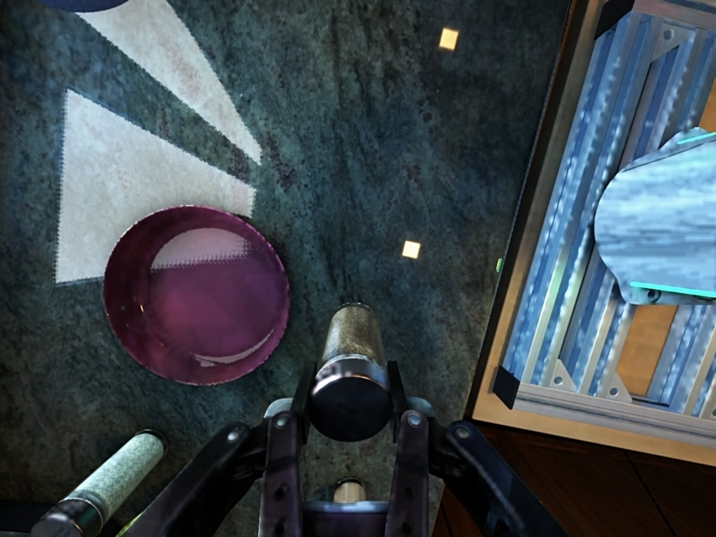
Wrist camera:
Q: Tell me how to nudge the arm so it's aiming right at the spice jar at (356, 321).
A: 0.3 centimetres right, then 2.2 centimetres up
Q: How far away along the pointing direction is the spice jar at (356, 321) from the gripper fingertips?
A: 2.3 centimetres
